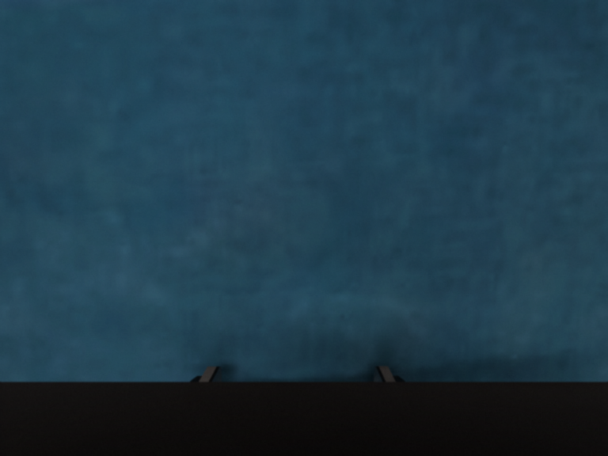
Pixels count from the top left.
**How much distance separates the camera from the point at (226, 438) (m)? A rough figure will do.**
0.03 m

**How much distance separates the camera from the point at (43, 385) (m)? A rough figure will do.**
0.04 m

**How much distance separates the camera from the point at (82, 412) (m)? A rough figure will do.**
0.03 m

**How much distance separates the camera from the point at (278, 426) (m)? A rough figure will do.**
0.03 m

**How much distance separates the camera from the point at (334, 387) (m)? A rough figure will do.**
0.04 m

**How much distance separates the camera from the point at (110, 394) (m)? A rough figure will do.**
0.04 m

